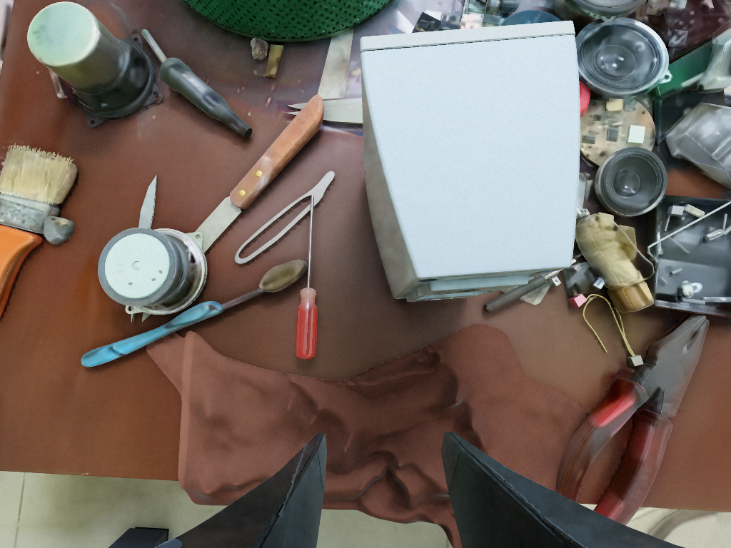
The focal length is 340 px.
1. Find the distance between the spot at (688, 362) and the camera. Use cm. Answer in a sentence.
It's about 27.5 centimeters away.
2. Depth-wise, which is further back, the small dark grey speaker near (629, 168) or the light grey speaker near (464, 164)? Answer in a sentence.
The small dark grey speaker is deeper.
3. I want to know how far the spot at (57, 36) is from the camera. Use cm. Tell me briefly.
26.3 centimeters or so.
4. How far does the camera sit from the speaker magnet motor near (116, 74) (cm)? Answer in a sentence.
The camera is 29.0 centimeters from the speaker magnet motor near (116, 74).
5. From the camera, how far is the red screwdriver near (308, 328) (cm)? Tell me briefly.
Somewhere near 28.1 centimeters.
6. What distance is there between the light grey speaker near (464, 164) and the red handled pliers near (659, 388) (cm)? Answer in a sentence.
That's roughly 27.1 centimeters.
